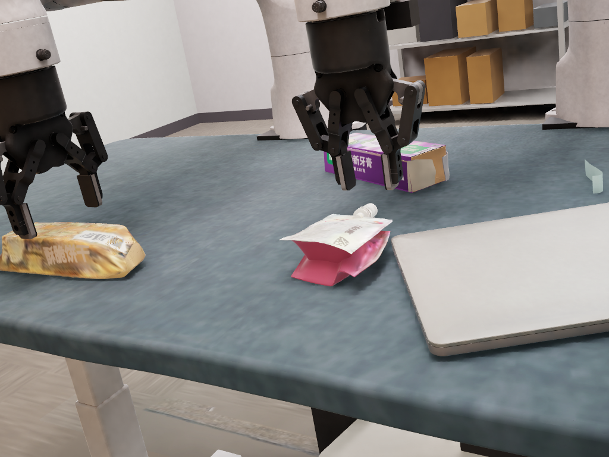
Between the gray closed laptop at 439,268 and pixel 78,405, what's closest to the camera?
Comparing how far the gray closed laptop at 439,268 and pixel 78,405 are from the camera, the nearer is the gray closed laptop at 439,268.
Figure out whether the pale curved strip at 598,187 or pixel 82,373 is nearer the camera.
Of pixel 82,373 and the pale curved strip at 598,187, the shallower in depth is the pale curved strip at 598,187.
I need to know: is the golden orange snack package at 85,243 over 54 in from the camera?
no
How far is the gray closed laptop at 439,268 to the golden orange snack package at 85,243?
The segment joining the gray closed laptop at 439,268 and the golden orange snack package at 85,243 has a length of 14.3 in.
